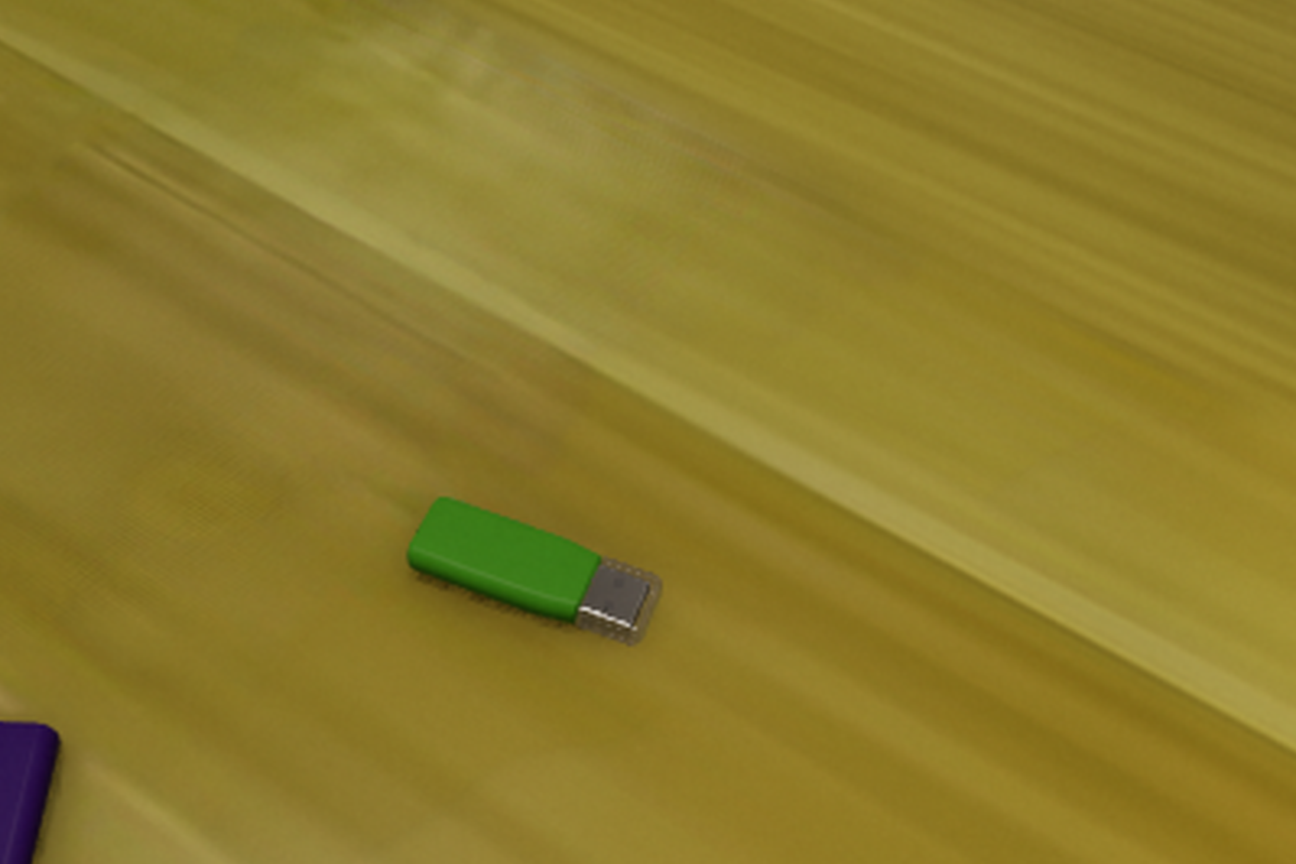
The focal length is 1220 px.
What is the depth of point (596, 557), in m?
0.260
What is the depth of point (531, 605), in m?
0.256
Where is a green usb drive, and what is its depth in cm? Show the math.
Position in the image: (475, 563)
Opposite edges: (419, 528), (587, 590)
Apparent size = sqrt((587 - 419)^2 + (590 - 528)^2) = 179 px
Real size ≈ 3.9 cm
Distance from the camera = focal length * real size / apparent size = 1220 * 3.9 / 179 = 26.6 cm
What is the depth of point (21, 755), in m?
0.232
